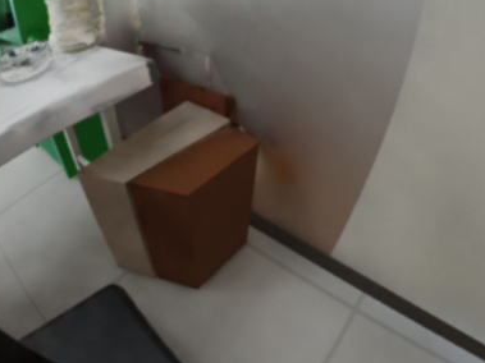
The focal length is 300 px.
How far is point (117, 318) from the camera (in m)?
0.781
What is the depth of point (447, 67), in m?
0.477
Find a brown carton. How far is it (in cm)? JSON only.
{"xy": [214, 205], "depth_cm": 84.7}
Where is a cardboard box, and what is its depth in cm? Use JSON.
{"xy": [129, 251], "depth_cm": 101.2}
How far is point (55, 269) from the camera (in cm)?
112.4
